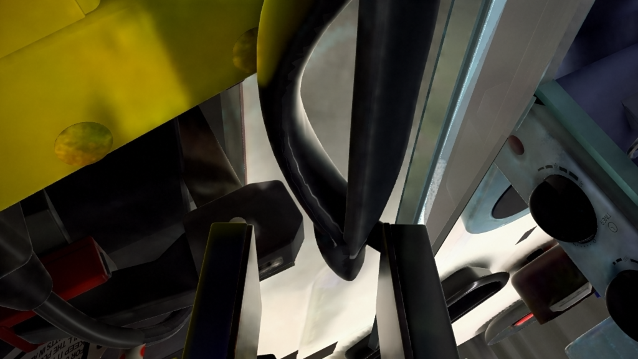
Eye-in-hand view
Depth to the black rectangular pan at (468, 287), please. Give it in centimeters.
=> 65.8
Determine the distance from the spot at (57, 308) to the black rectangular pan at (468, 287). Give it in centimeters.
=> 57.1
Range to the spot at (356, 328) in centimeters?
=> 67.1
The spot at (83, 351) further away than the spot at (341, 207)?
=> Yes.
How far is the spot at (295, 224) from me, looking through this camera in centimeters?
=> 19.5
Which is at less depth: the spot at (215, 101) or the spot at (57, 308)?
=> spot at (57, 308)
What's the camera depth reading for the spot at (193, 349) in centimeters?
=> 7.1
